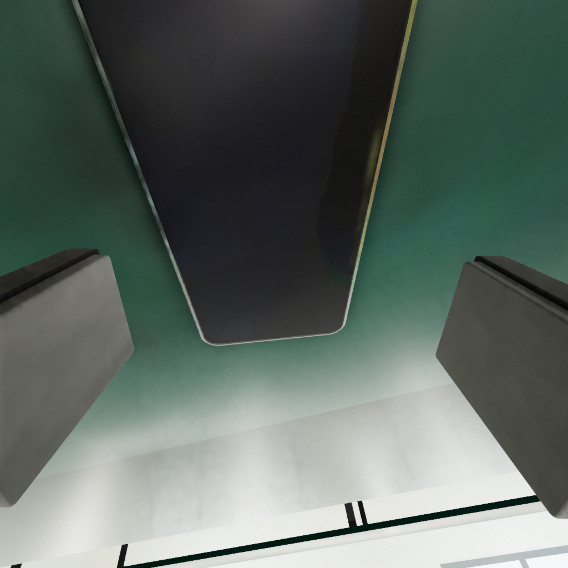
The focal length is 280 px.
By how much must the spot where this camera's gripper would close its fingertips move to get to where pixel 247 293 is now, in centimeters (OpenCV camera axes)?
(-1.7, -0.2, 5.8)

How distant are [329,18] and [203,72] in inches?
1.28

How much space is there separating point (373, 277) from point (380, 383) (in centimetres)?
12.6

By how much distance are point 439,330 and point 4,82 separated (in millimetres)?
224

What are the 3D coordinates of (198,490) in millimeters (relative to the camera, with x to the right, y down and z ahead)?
(-129, 312, 419)

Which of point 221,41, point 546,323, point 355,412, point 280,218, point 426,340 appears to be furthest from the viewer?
point 355,412

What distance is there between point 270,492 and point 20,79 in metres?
0.59

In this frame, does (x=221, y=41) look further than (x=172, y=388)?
No

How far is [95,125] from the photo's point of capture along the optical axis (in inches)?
3.26

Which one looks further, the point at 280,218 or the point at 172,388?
the point at 172,388

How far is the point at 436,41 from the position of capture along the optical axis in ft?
0.26

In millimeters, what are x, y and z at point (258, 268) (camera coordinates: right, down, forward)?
(-11, -6, 116)

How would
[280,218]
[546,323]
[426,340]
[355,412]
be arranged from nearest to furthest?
[546,323], [280,218], [426,340], [355,412]

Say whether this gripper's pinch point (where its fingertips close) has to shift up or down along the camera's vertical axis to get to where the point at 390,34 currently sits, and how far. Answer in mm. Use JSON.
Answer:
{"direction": "up", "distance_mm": 68}

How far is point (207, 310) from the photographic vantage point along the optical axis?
0.13 m

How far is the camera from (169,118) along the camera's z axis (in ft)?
0.25

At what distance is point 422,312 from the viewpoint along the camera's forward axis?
0.546 ft

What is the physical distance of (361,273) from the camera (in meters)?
0.14

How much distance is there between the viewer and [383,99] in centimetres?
7.8

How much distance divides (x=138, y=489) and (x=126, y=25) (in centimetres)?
48.8

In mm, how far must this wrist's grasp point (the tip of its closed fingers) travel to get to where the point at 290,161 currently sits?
49

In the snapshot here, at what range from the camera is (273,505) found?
585mm

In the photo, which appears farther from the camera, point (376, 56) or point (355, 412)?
point (355, 412)

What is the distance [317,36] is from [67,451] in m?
0.35

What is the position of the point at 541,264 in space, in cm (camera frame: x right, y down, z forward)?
(13.8, -1.0, 14.8)

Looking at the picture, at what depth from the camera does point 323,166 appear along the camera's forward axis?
0.292 ft

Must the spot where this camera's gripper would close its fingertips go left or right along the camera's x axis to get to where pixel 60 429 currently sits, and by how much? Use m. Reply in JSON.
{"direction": "left", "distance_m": 0.040}
